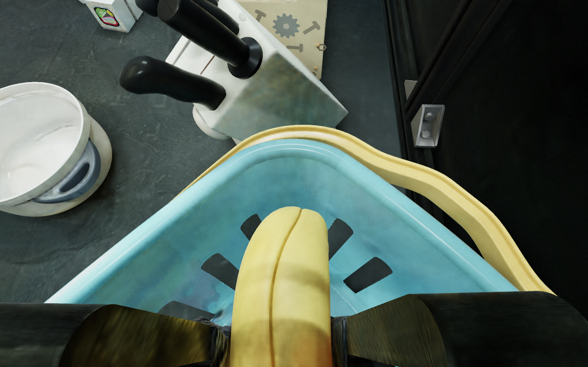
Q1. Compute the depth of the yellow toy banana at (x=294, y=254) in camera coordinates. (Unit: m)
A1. Around 0.092 m.

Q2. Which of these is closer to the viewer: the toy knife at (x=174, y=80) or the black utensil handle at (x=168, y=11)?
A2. The black utensil handle is nearer.

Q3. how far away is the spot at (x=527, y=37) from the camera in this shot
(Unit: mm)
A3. I'd estimate 159 mm.

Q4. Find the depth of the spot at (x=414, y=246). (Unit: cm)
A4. Around 13.5 cm.

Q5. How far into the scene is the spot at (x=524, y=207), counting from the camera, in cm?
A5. About 15.8 cm from the camera.

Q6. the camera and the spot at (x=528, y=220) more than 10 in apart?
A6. No.

